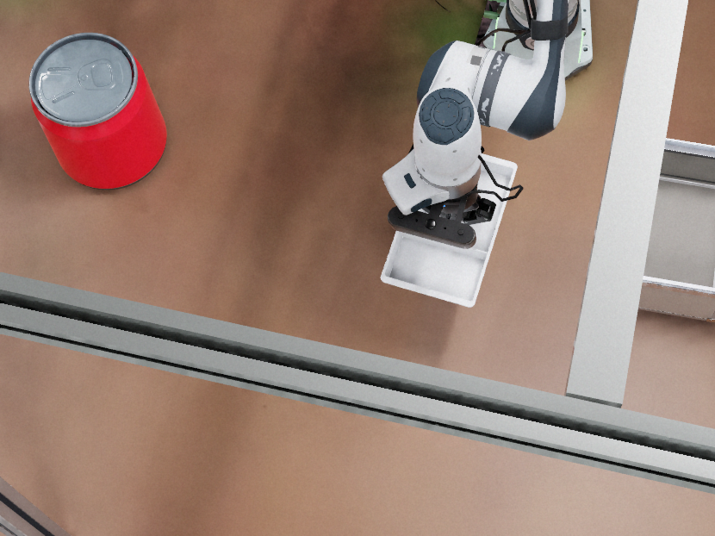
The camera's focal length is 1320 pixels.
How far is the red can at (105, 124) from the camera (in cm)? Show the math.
Real span ≈ 26.0 cm
Opposite edges: (62, 38), (134, 183)
Apparent span = √((134 − 62)² + (183 − 38)²) = 162 px
Depth = focal length × real span / apparent span = 1320 × 26.0 / 162 = 211.9 cm
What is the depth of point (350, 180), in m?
2.179
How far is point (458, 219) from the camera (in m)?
1.777
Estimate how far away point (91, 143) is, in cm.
202.4
